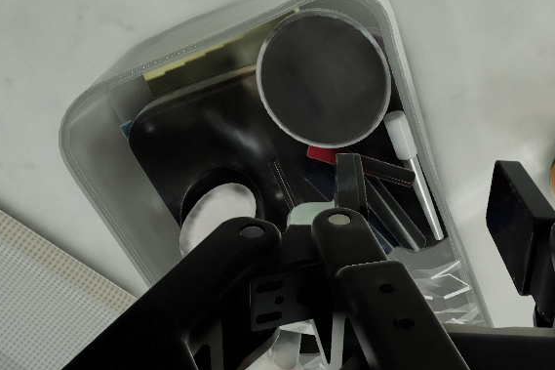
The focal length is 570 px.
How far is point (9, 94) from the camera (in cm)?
27.6
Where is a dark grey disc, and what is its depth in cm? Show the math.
Pixel: (336, 71)
Opposite edges: (273, 28), (374, 129)
Size in pixels = √((374 - 273)² + (129 - 28)²) = 143 px
True size ≈ 5.9 cm
Depth = focal length × true size / size in pixels = 570 × 5.9 / 143 = 23.5 cm
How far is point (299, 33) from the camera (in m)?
0.230
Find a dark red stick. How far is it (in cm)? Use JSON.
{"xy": [381, 171], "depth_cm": 25.1}
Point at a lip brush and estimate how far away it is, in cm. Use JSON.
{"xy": [397, 121], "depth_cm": 24.8}
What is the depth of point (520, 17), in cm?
25.1
